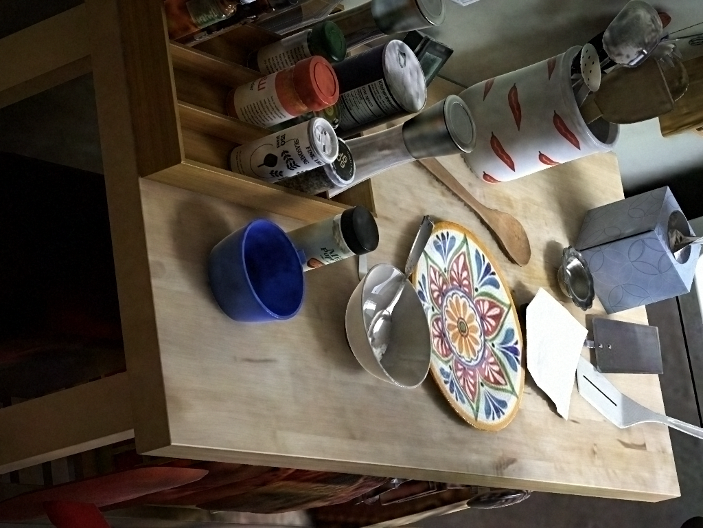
### What's nearer the camera in this picture, the blue tissue box at [628, 259] or the surface at [71, 338]?
A) the surface at [71, 338]
B) the blue tissue box at [628, 259]
A

### Find the depth of the slotted spoon at [592, 56].
A) 2.36m
B) 4.94m
A

### What's the distance to the blue container at [272, 287] from the camera position?
A) 3.87m
B) 7.31m
C) 2.05m
C

### does the spice jar at [259, 104] exceed 1m in distance from the camera
A) Yes
B) No
A

### What is the depth value of the surface at [207, 471]?
A) 2.16m
B) 3.82m
A

### If you measured straight from the blue container at [272, 287] to the slotted spoon at [592, 56] with a ruler, what would you get?
A) 1.15m
B) 2.34m
C) 0.56m
C

### Estimate the camera's range to the surface at [557, 298].
A) 2.67m
B) 4.13m
A

### what is distance of the surface at [326, 319] to the camera
A) 3.47m
B) 5.57m
C) 2.16m
D) 8.95m
C

